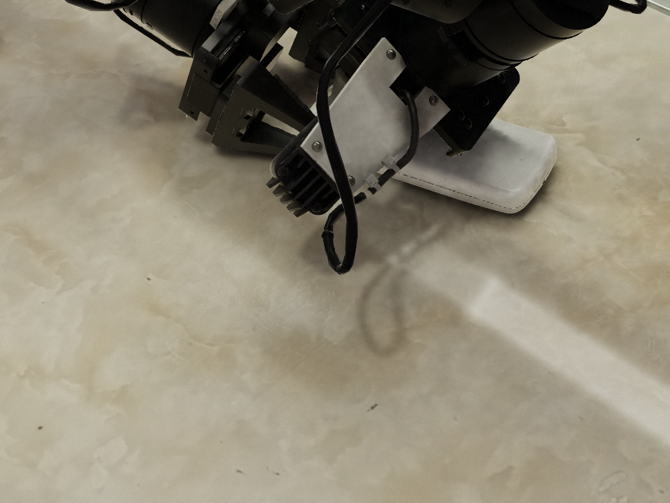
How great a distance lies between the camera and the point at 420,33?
2.132 ft

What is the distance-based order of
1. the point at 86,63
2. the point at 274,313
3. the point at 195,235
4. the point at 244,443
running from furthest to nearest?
the point at 86,63, the point at 195,235, the point at 274,313, the point at 244,443

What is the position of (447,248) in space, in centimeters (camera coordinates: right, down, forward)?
(6.1, -0.2, 71.1)

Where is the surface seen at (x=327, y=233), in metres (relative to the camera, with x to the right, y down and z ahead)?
(-0.004, -0.009, 0.628)

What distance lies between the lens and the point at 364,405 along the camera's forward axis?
2.137ft

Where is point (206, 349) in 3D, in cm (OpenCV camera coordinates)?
(-6.8, 5.1, 69.0)

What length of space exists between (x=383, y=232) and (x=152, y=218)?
5.39 inches

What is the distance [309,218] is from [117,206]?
0.117 meters

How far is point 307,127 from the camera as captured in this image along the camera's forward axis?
0.667 metres

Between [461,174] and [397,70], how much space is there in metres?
0.083

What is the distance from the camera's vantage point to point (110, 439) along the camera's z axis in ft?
2.166

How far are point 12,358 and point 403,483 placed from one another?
228 mm

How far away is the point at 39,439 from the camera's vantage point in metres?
0.667

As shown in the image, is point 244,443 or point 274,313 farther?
point 274,313

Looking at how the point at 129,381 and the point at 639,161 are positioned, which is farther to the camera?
the point at 639,161

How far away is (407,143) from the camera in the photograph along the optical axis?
66.3 cm

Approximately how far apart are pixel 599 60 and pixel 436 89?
0.542 ft

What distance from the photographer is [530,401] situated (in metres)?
0.639

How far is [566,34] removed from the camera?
60.3 cm

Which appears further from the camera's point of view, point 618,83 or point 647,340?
point 618,83

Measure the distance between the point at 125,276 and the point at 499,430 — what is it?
0.762 ft

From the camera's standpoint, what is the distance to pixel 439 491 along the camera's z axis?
613 mm

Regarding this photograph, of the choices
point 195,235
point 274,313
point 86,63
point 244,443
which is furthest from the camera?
point 86,63
